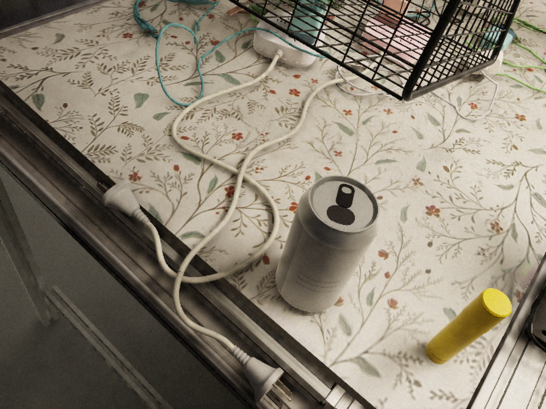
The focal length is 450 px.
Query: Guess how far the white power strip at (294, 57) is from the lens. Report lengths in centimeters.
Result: Around 66.2 cm
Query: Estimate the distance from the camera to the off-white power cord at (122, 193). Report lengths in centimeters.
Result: Around 46.1 cm
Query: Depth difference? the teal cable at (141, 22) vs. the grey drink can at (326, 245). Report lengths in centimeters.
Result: Around 33.3 cm
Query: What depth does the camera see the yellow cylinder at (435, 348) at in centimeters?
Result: Around 40.5 cm
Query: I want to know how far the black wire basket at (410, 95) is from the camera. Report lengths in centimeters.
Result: Around 15.9 cm
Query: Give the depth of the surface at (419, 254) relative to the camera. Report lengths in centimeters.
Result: Around 49.4 cm
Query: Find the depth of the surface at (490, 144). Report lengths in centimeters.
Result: Around 63.8 cm
